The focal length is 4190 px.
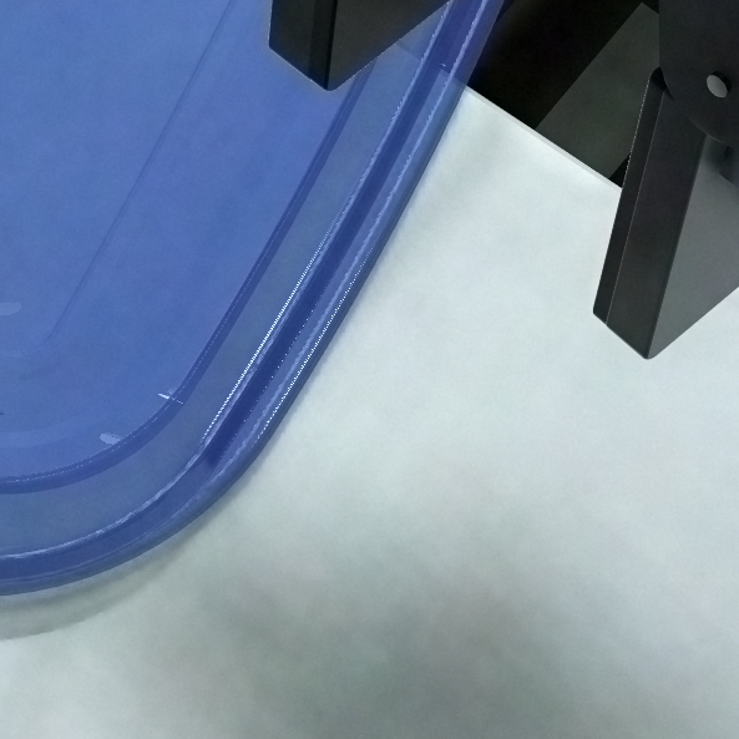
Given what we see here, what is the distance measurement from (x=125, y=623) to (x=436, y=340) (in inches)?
1.91

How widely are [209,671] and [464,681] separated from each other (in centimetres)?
2.9

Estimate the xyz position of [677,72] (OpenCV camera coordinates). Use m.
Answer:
(0.025, -0.024, 0.340)

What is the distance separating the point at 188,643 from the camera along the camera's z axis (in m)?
0.473

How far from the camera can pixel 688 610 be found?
46.9 cm

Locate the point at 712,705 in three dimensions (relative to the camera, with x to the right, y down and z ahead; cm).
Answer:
(3.8, 3.7, 46.5)

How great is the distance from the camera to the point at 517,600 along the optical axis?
47.1 cm

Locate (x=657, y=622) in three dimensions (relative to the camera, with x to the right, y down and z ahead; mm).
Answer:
(32, 28, 469)

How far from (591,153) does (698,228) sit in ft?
3.793

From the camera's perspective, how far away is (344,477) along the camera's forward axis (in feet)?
1.569

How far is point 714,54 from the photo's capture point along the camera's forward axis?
1.099ft

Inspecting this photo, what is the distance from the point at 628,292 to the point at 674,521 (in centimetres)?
10.8

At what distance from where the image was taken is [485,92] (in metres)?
1.526

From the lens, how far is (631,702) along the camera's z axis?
0.466 meters

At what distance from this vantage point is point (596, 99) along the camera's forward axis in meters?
1.521

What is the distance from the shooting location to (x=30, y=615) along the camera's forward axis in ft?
1.559

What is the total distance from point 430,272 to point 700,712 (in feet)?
0.201
